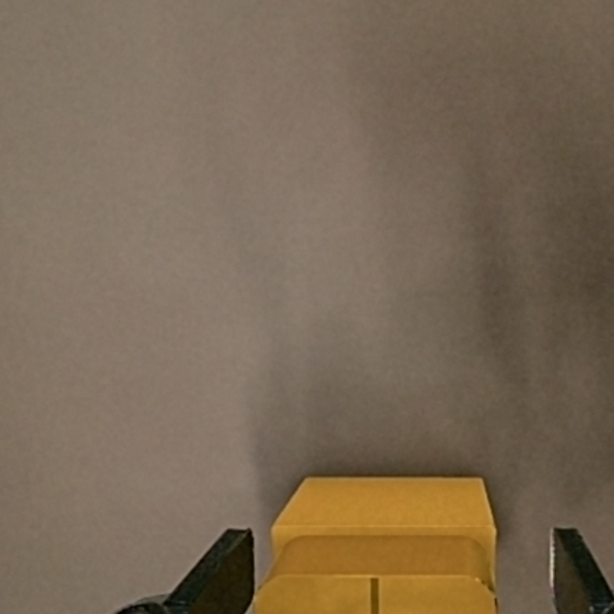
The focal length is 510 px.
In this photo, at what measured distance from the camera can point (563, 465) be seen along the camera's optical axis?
156 mm

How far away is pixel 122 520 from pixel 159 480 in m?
0.021

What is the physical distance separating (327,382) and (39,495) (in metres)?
0.110

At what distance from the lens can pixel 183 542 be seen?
0.192 metres

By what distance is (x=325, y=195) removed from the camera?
17.4cm

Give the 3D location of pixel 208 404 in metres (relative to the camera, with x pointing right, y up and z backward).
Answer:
(-0.029, -0.035, -0.187)

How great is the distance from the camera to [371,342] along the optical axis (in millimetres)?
172

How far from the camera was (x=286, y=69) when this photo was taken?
0.575 feet

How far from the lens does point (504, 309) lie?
160 millimetres

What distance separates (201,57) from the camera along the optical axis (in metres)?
0.182

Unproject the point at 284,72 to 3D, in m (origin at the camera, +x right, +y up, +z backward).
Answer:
(-0.002, 0.072, -0.176)

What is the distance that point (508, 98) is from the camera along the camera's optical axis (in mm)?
157

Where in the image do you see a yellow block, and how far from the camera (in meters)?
[371, 549], 0.128 meters

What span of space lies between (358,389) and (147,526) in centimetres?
9.1
